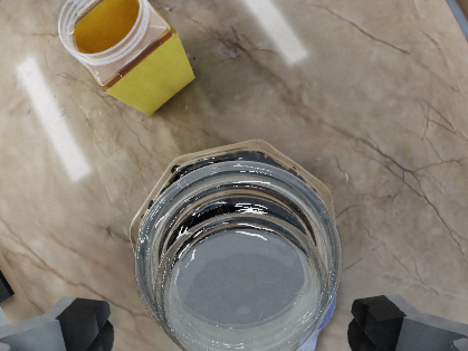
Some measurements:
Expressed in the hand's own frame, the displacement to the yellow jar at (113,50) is 57 millimeters to the left, 103 millimeters up and 57 millimeters forward.
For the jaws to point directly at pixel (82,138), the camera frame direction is up.
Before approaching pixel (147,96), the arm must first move 60 millimeters to the left and 95 millimeters up.
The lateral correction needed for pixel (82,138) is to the left.
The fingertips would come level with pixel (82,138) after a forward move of 186 millimeters.
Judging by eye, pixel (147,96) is 217 millimeters from the camera.
